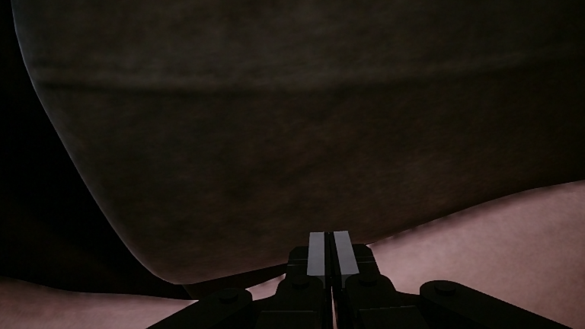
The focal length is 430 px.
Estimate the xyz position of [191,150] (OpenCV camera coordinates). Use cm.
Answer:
(-3.7, -0.5, 15.7)

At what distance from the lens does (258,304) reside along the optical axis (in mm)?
115

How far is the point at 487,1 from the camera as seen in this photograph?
152mm

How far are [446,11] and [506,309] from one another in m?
0.102

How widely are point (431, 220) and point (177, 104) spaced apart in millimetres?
154

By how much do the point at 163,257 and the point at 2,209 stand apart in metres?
0.076

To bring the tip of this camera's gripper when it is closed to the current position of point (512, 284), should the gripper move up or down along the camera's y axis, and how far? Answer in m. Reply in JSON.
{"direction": "down", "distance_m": 0.020}

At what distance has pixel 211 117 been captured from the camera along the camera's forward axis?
0.495 feet

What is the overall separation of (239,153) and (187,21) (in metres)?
0.050

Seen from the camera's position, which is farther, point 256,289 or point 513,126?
point 256,289

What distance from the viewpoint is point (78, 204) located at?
0.683 feet

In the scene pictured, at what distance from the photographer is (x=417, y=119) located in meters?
0.175

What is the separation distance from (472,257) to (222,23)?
0.511 feet

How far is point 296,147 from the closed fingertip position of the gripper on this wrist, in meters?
0.047

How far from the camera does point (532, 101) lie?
0.184m

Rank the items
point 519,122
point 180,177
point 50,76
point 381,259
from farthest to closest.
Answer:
point 381,259 > point 519,122 > point 180,177 > point 50,76

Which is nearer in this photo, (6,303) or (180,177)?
(180,177)

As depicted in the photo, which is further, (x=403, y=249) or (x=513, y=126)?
(x=403, y=249)

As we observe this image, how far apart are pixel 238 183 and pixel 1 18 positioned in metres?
0.099

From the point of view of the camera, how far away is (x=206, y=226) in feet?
0.619

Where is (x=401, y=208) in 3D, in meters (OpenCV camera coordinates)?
(0.055, 0.022, 0.217)

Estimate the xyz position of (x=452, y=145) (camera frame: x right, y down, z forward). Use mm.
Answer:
(71, -9, 191)

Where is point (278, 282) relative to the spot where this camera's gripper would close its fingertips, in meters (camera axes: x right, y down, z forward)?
(-0.021, 0.025, 0.068)

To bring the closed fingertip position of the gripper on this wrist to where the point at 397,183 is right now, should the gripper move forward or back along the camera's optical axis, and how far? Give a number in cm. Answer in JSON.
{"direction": "forward", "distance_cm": 5.0}

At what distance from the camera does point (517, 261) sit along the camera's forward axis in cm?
20.1

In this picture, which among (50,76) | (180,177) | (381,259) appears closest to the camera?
(50,76)

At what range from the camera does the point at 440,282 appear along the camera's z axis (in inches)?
4.19
